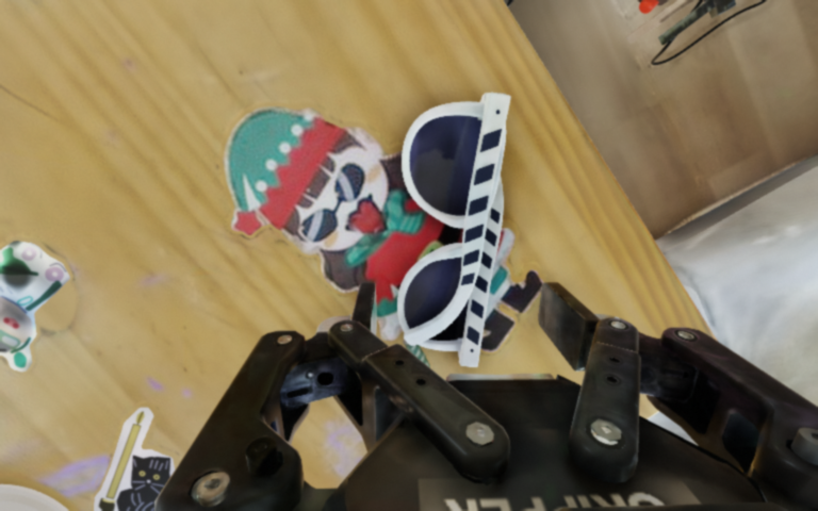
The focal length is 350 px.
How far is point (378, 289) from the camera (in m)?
0.177
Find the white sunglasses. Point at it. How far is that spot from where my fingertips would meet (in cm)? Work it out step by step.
Where the fingertips would meet: pixel (455, 293), depth: about 17.0 cm
White sunglasses: pixel (455, 198), depth: about 16.2 cm
Ahead = object depth - fingertip depth = 16.2 - 17.0 = -0.8 cm
Right of the fingertips: about -0.1 cm
Down from the fingertips: about -4.5 cm
Distance = sqrt(ahead^2 + right^2 + down^2) = sqrt((-0.8)^2 + (-0.1)^2 + (-4.5)^2) = 4.6 cm
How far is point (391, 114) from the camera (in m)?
0.164
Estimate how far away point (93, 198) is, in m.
0.164
